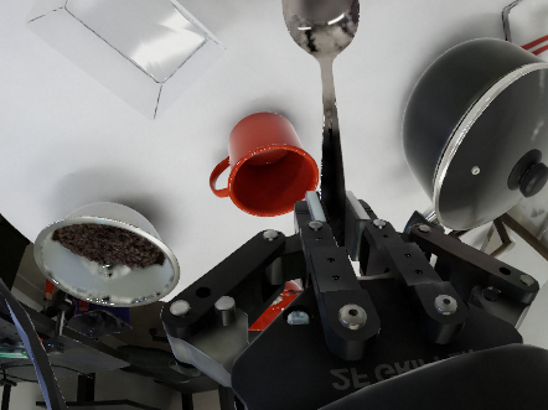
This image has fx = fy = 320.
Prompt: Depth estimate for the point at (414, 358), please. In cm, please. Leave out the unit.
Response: 6.6

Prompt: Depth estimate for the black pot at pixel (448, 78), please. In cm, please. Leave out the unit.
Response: 27.9

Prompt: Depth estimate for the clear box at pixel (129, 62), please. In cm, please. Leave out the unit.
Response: 26.7

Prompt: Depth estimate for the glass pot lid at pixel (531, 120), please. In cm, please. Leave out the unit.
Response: 24.1

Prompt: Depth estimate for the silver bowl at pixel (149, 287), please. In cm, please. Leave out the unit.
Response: 43.3

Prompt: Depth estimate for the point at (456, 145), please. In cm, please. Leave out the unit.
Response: 26.1

